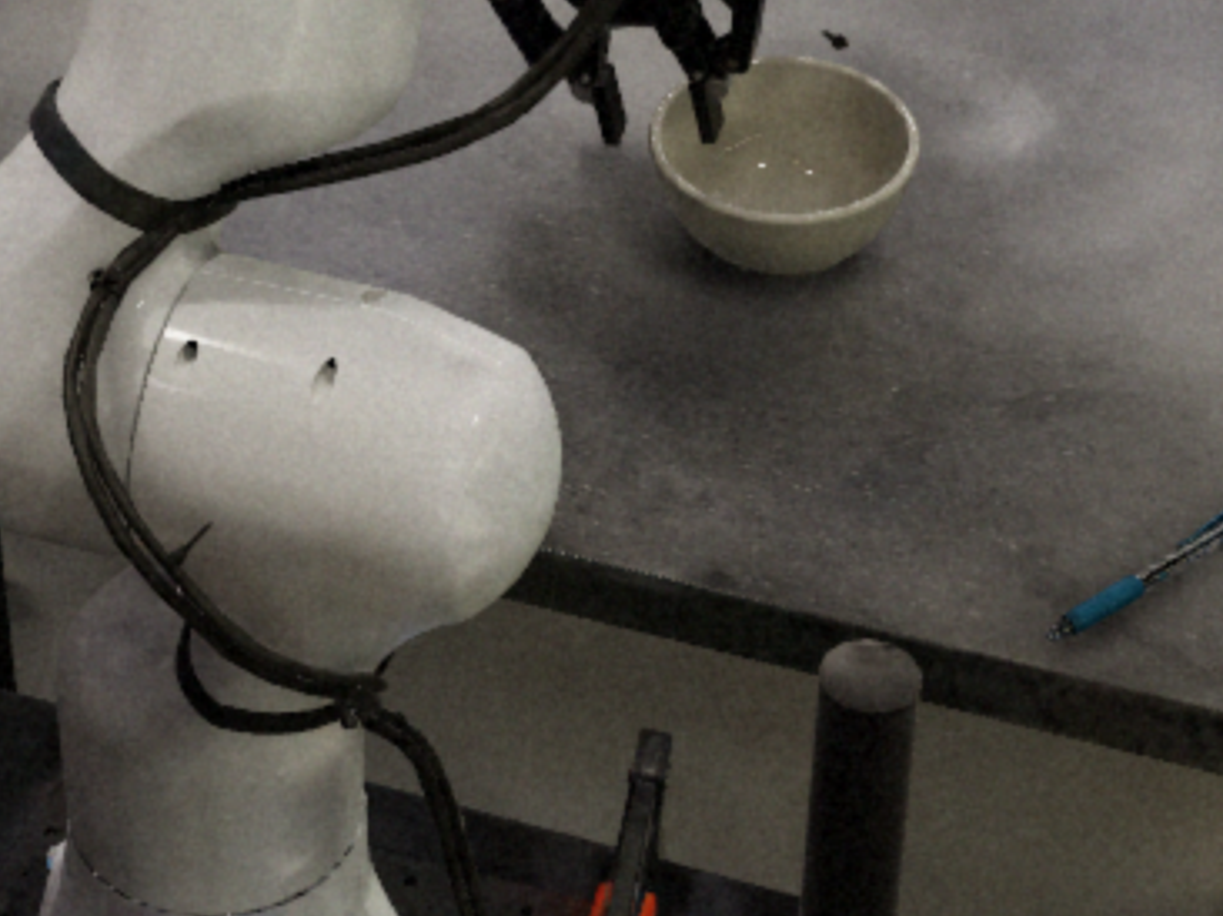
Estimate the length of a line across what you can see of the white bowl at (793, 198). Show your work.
True size ~ 12.5 cm
Opposite edges: (654, 167), (914, 167)
Size in pixels = 914 - 654 = 260 px
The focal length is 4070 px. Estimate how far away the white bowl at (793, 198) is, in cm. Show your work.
Distance from the camera = focal length * true size / size in pixels = 4070 * 12.5 / 260 = 195.7 cm
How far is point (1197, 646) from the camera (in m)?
1.794
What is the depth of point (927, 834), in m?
2.343
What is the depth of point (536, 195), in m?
2.070
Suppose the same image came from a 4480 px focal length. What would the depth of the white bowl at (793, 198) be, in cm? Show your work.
Distance from the camera = focal length * true size / size in pixels = 4480 * 12.5 / 260 = 215.4 cm
